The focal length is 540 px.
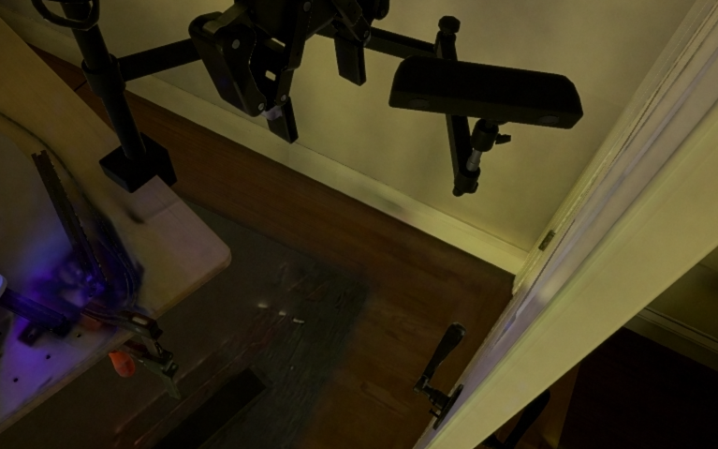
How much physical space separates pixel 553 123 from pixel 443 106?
105 millimetres

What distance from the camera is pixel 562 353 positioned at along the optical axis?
32.7 centimetres

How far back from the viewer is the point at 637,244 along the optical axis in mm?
232

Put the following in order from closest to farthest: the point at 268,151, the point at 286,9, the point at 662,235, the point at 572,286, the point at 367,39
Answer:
1. the point at 662,235
2. the point at 572,286
3. the point at 286,9
4. the point at 367,39
5. the point at 268,151

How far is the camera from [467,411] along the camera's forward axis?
19.14 inches

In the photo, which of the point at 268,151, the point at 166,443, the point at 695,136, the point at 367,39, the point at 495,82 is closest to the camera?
the point at 695,136

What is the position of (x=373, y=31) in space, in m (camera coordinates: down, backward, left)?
(-0.265, -0.739, -0.020)

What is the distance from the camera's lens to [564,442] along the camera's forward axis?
154.2 cm

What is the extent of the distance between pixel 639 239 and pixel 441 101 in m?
0.274

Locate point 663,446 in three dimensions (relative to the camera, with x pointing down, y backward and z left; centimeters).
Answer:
(64.3, -155.3, -88.5)

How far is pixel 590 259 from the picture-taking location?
10.11 inches

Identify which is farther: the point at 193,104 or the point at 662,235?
the point at 193,104

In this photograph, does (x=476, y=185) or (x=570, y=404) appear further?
(x=570, y=404)

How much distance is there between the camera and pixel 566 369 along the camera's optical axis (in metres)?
0.336

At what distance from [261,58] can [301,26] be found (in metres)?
0.041

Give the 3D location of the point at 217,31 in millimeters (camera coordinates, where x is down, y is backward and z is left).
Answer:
(-99, -281, 72)

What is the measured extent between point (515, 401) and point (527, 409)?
0.298m

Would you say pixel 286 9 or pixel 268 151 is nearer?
pixel 286 9

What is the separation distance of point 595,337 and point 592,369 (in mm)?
1540

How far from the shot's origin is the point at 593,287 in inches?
10.58

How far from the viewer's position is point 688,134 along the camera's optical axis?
0.184 m

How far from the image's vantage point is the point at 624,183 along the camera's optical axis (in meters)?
0.323

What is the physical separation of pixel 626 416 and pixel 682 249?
162.5 centimetres
